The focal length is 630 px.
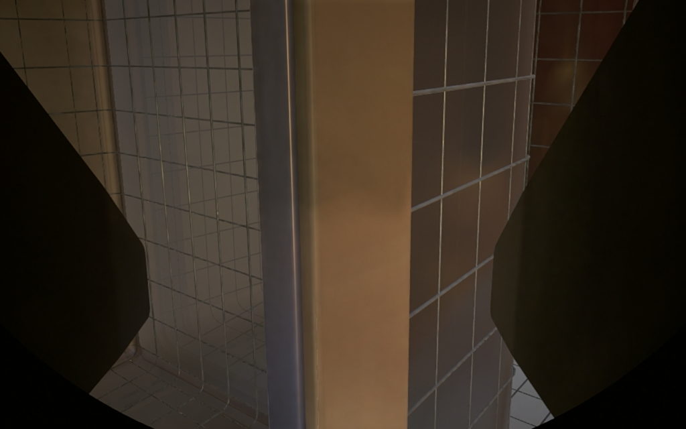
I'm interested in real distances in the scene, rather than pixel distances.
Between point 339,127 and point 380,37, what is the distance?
0.072ft

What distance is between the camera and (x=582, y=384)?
0.215 feet

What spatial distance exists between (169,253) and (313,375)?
38.5 centimetres

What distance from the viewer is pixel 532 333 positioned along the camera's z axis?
0.080 metres

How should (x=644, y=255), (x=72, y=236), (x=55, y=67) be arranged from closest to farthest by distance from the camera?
1. (x=644, y=255)
2. (x=72, y=236)
3. (x=55, y=67)

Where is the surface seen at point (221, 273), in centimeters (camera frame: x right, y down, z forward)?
(-8.8, 4.2, 45.7)

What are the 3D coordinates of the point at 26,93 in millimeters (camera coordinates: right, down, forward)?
(-32, -12, 63)

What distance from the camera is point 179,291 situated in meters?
0.500

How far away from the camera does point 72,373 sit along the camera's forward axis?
2.91 inches

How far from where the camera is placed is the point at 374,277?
14.5 centimetres

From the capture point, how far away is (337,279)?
13.5cm

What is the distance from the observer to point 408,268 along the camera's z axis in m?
0.155

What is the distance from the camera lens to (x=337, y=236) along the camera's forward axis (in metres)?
0.133

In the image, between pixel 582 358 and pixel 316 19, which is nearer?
pixel 582 358

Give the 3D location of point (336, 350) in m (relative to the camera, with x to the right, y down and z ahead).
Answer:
(-0.001, 0.030, 0.139)

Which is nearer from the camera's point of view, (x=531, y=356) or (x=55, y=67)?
(x=531, y=356)

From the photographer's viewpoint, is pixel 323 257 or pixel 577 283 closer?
pixel 577 283

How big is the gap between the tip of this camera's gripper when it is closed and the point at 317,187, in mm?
30

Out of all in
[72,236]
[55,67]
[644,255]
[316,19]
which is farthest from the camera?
[55,67]

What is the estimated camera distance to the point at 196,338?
498 mm

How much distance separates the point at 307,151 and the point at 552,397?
6.8cm

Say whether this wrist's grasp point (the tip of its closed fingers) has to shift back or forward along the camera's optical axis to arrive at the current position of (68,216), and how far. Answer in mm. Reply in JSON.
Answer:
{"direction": "back", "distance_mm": 27}

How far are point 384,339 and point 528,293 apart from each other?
0.075 m

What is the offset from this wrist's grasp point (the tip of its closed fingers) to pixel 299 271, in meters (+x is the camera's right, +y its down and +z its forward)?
(-0.005, 0.002, 0.032)

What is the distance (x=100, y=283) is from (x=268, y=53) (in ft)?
0.196

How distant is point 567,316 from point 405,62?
85 millimetres

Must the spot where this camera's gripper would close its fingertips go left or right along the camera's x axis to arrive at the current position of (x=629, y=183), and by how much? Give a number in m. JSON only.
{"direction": "right", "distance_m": 0.029}
